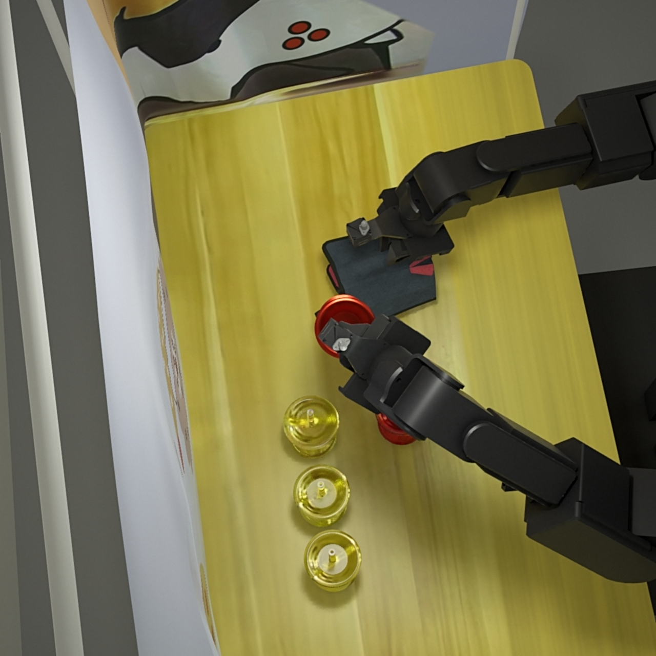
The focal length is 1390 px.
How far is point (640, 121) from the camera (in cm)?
173.7
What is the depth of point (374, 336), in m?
1.504
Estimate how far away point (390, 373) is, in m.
1.461
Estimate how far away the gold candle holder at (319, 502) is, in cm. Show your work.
True size ≈ 7.3 cm
Edges: (293, 495), (350, 495)
Size in pixels = 350 - 293 = 57 px
Depth = focal length × true size / size in pixels = 1390 × 7.3 / 57 = 178.0 cm
